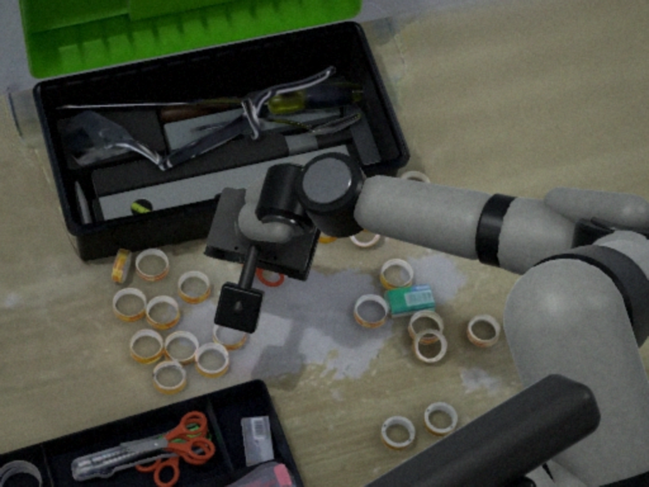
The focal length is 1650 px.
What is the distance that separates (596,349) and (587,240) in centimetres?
27.1

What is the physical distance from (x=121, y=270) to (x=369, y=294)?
0.887ft

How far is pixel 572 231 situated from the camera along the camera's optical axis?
4.597ft

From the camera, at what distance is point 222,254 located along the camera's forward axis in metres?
1.678

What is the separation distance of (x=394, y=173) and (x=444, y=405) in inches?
10.58

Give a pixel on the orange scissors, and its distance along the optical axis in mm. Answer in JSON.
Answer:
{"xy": [174, 461], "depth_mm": 1695}

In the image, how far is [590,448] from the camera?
1093 mm

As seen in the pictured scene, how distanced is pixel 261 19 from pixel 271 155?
0.156 m

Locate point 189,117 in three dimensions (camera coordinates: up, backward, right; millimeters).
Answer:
(145, -1897, -155)

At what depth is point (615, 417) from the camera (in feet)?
3.577

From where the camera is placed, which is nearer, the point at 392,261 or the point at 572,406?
the point at 572,406

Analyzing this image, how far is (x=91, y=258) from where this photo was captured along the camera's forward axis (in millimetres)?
1806

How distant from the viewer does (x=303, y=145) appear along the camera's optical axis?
1.882 metres

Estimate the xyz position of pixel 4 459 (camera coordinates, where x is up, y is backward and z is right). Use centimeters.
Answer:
(-21.8, -166.5, -32.2)

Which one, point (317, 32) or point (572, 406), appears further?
point (317, 32)

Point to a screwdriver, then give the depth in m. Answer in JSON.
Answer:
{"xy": [349, 95], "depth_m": 1.885}

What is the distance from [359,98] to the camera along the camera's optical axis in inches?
74.52

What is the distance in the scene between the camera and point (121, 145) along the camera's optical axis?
6.050 feet

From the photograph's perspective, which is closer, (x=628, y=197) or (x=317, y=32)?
(x=628, y=197)
